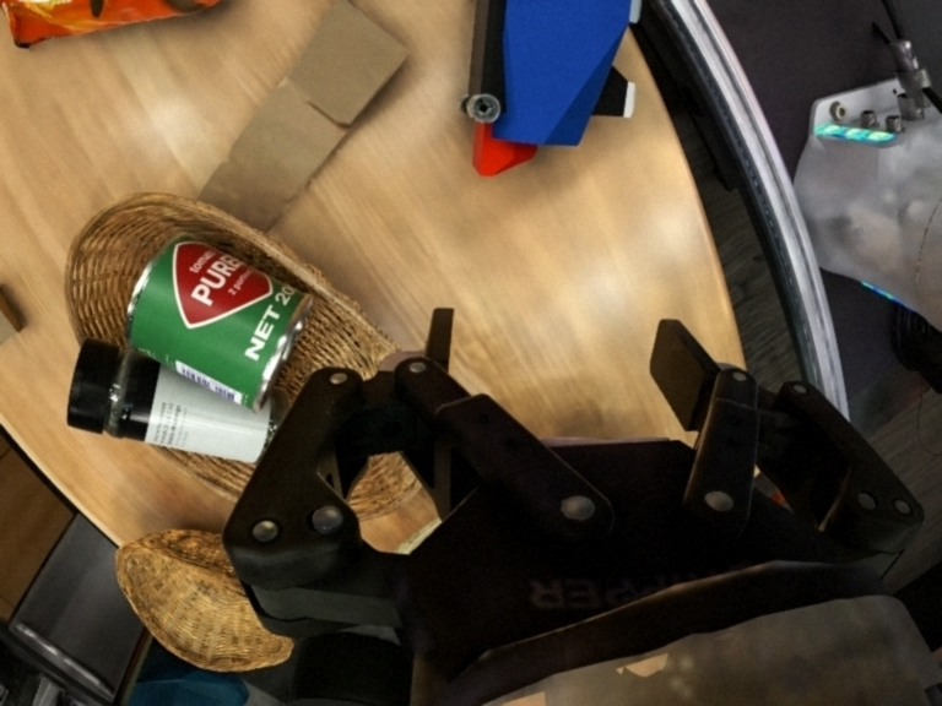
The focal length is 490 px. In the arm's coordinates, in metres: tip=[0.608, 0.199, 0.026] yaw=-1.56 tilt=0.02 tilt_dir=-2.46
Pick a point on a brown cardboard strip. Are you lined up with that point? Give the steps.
Brown cardboard strip: pixel (330, 59)
Where the gripper would land: (525, 248)
Error right in the image ≈ -0.097 m
Error up in the image ≈ 0.095 m
Image right, in the arm's axes = (cos(yaw), sin(yaw)) = (cos(-1.56), sin(-1.56)) = (0.011, -1.000)
Image up, in the arm's axes = (-sin(yaw), cos(yaw)) = (1.000, 0.011)
Move = error right × image right + error up × image up = -0.097 × (0.011, -1.000) + 0.095 × (1.000, 0.011) = (0.094, 0.098) m
Target = tip + move = (0.608, 0.199) + (0.094, 0.098) = (0.702, 0.297) m
Length of the move = √(0.094² + 0.098²) = 0.136 m
Lined up (within 0.02 m)? 0.136 ≥ 0.02, so no
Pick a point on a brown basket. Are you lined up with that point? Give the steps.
Brown basket: pixel (206, 571)
Where the gripper would land: (525, 248)
Error right in the image ≈ -0.203 m
Error up in the image ≈ -0.200 m
Image right, in the arm's axes = (cos(yaw), sin(yaw)) = (cos(-1.56), sin(-1.56)) = (0.011, -1.000)
Image up, in the arm's axes = (-sin(yaw), cos(yaw)) = (1.000, 0.011)
Move = error right × image right + error up × image up = -0.203 × (0.011, -1.000) + (-0.200) × (1.000, 0.011) = (-0.202, 0.201) m
Target = tip + move = (0.608, 0.199) + (-0.202, 0.201) = (0.406, 0.400) m
Length of the move = √((-0.202)² + 0.201²) = 0.285 m
Lined up (within 0.02 m)? 0.285 ≥ 0.02, so no
